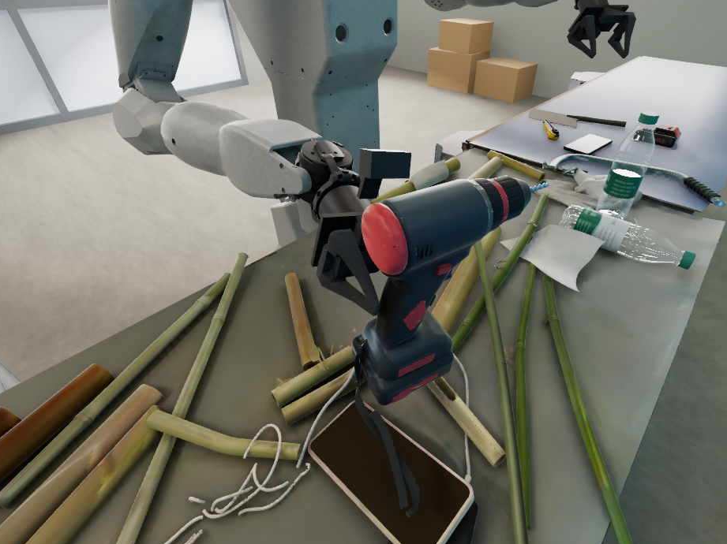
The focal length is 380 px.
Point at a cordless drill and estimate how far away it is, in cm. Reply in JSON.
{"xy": [426, 251], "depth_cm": 27.3}
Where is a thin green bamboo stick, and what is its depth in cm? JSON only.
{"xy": [504, 380], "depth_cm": 46.1}
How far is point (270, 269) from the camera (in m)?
0.68
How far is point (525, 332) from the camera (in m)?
0.55
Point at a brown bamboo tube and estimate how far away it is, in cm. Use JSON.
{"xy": [90, 385], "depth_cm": 45.9}
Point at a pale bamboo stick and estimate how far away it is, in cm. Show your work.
Pixel: (213, 442)
Endpoints: (147, 417), (247, 449)
Span in pixels = sqrt((247 - 147)^2 + (449 - 417)^2) = 105 px
Real span ≈ 11.8 cm
Distance from the camera = focal length * real span / span in pixels = 380 * 11.8 / 105 = 42.7 cm
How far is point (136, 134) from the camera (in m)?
0.62
